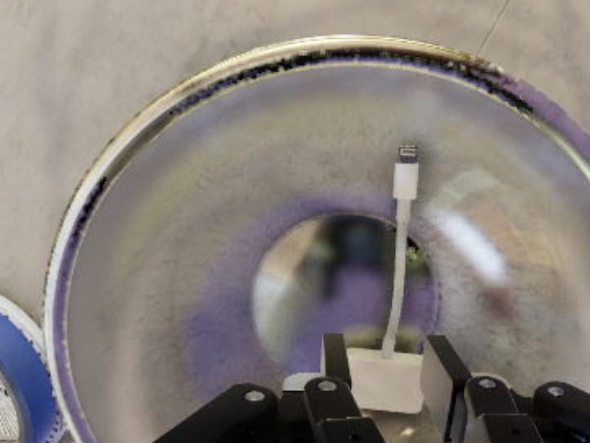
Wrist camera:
Question: Estimate how far from the lens the blue tape at column 10, row 365 is.
Answer: 193 millimeters.

Question: From the camera's point of view, which is nearer: the white adapter at column 394, row 388 or the spot at pixel column 219, row 165?
Answer: The spot at pixel column 219, row 165.

Question: How far off is the white adapter at column 394, row 388 from the blue tape at column 10, row 365?
Answer: 175 millimeters.

Question: The spot at pixel column 151, row 111: less than 200 millimeters from camera? (Y/N)
Answer: Y.

Question: What margin of depth does the spot at pixel column 51, row 102 have over the spot at pixel column 505, row 143?
Answer: 56 millimeters.

